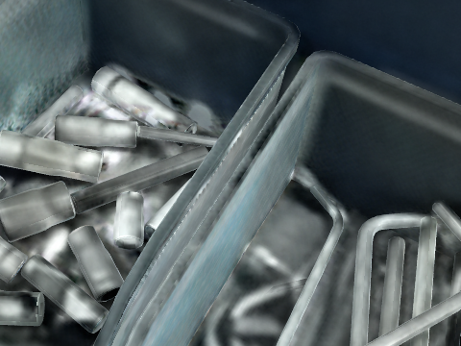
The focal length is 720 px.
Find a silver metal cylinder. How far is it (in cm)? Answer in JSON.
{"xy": [50, 276], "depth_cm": 31.3}
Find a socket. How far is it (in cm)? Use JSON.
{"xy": [6, 306], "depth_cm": 30.5}
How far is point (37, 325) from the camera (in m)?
0.308
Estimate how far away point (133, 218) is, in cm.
32.6
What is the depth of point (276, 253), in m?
0.333
